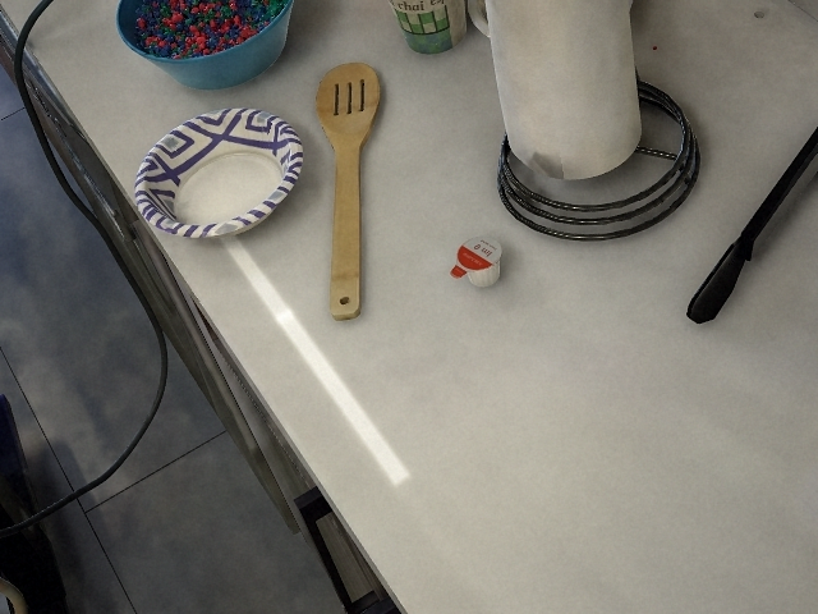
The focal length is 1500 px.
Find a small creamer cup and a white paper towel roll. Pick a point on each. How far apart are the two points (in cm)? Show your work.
Small creamer cup: pixel (482, 273), depth ~ 119.3 cm
White paper towel roll: pixel (537, 54), depth ~ 111.3 cm
Offset in the image plane ~ 16.4 cm
Depth offset = 119.3 - 111.3 = 8.0 cm
Total distance = sqrt(offset in the image plane**2 + depth offset**2) = sqrt(16.4**2 + 8.0**2) = 18.2 cm
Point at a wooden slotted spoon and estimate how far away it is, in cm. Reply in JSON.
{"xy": [345, 285], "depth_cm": 123.1}
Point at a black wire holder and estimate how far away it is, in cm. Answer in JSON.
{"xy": [672, 111], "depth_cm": 126.5}
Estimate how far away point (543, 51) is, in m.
1.109
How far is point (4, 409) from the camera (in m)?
2.287
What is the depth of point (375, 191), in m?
1.303
